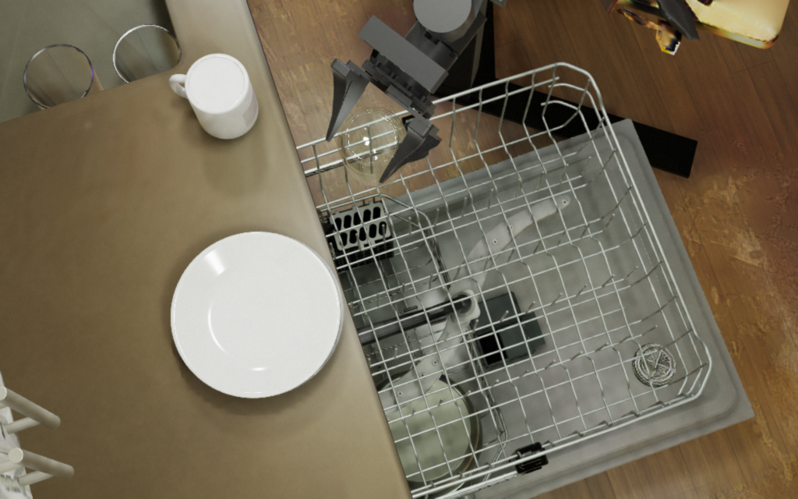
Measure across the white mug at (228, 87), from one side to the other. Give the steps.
Real size ≈ 8.4 cm
Edges: (196, 114), (247, 73)
Size in the image = √((247 - 196)² + (114 - 73)²) = 65 px
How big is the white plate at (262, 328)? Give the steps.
Real size ≈ 20.4 cm
Edges: (170, 314), (340, 314)
Size in the image = 340 - 170 = 170 px
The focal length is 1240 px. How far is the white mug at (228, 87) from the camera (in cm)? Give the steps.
Distance from the camera = focal length · real size / size in the image = 1240 · 8.4 / 65 = 160.2 cm
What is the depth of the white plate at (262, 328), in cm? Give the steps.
Distance from the camera = focal length · real size / size in the image = 1240 · 20.4 / 170 = 148.8 cm
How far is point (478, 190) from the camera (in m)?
2.29
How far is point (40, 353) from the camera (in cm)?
153.0
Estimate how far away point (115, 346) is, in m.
1.53
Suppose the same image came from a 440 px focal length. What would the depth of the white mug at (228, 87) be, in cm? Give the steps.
Distance from the camera = focal length · real size / size in the image = 440 · 8.4 / 65 = 56.9 cm
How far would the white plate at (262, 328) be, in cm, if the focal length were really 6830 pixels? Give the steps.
Distance from the camera = focal length · real size / size in the image = 6830 · 20.4 / 170 = 819.6 cm
